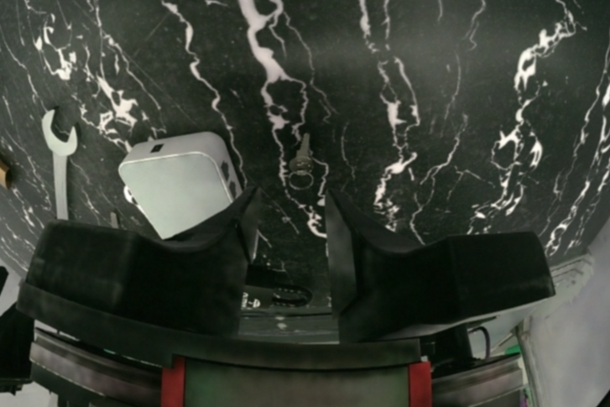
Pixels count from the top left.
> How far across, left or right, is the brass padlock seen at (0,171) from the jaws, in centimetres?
left by 29.9 centimetres
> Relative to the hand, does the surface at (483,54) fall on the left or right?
right
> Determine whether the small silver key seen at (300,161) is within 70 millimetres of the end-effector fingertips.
yes
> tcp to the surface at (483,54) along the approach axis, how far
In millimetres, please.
~46 millimetres
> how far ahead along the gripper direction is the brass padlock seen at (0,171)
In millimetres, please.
~19 millimetres
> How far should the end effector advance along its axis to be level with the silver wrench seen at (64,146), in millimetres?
~29 millimetres
